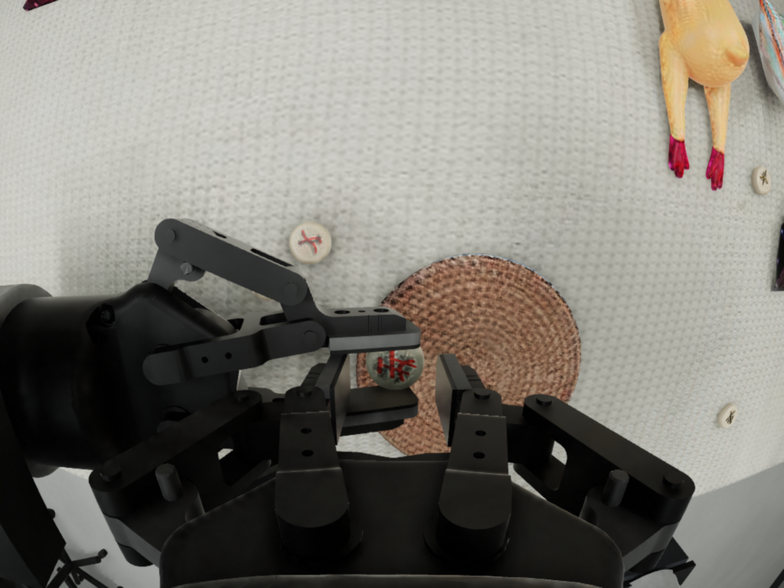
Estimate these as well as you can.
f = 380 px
Operator: The gripper tips — how far from the rubber chicken @ (693,30)?
Robot: around 0.295 metres
Operator: How far is point (484,370) laterally from where the fingertips are?
Robot: right 0.061 metres
Operator: lateral/vertical alignment correction for point (417,329)
Robot: right 0.010 metres and up 0.020 metres
Operator: Tell me the gap between the fingertips and point (530,334).
Robot: around 0.128 metres
Operator: What is the depth gap between the gripper fingertips and point (417,329), along the approach direction only?
Robot: around 0.007 metres
Operator: How far does the TCP still need to travel forward to reach the level of point (484,370)?
Robot: around 0.090 metres
